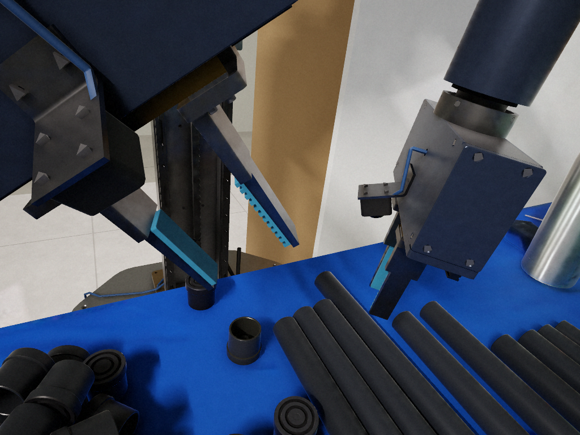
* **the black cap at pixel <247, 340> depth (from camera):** 0.309 m
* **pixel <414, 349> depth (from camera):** 0.346 m
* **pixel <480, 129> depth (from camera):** 0.225 m
